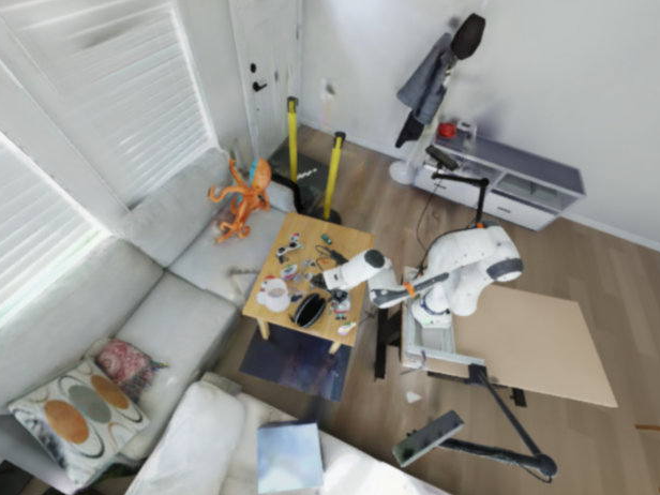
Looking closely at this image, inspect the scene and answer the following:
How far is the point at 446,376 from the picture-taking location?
1.727m

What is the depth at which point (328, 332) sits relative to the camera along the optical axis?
3.573 ft

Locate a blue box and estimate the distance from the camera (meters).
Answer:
(294, 452), 1.232 meters

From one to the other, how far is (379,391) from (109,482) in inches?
66.09

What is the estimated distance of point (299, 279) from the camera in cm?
119.2

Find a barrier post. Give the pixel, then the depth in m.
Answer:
[293, 104], 1.967 m

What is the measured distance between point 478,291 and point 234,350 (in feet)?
5.450

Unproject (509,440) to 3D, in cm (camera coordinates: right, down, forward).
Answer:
(125.1, 135.3, 175.7)

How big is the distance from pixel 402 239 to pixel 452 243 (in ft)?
6.079

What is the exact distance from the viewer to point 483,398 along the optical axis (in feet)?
6.182

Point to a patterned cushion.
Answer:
[76, 413]

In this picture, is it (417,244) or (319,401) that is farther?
(417,244)

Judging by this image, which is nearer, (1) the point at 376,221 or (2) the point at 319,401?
(2) the point at 319,401

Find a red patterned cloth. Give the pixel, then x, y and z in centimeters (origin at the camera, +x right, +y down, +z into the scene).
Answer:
(109, 355), at (-119.6, 58.2, 136.2)

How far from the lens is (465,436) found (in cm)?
174.0

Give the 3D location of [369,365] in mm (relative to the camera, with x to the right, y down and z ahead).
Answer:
(292, 899, 1909)

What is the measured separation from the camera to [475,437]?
174.3 cm

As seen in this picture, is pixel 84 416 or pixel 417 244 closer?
pixel 84 416

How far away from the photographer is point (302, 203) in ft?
8.733

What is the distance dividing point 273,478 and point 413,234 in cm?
222.3

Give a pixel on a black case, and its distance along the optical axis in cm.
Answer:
(317,308), 114.0 cm

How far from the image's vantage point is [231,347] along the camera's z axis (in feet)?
6.117
